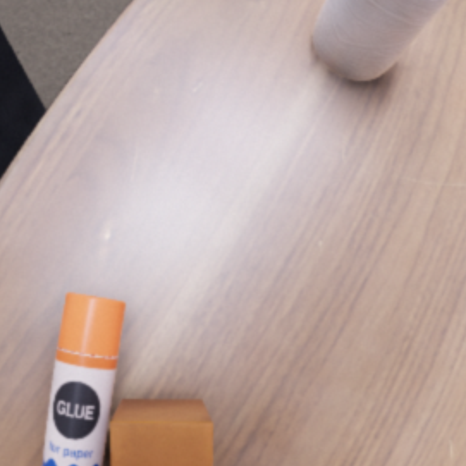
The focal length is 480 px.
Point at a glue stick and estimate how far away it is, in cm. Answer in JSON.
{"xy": [83, 453], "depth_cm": 19.7}
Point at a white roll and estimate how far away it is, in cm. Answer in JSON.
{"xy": [358, 7], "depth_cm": 18.3}
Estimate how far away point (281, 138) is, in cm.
23.7
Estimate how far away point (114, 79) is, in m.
0.235
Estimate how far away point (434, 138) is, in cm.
24.1
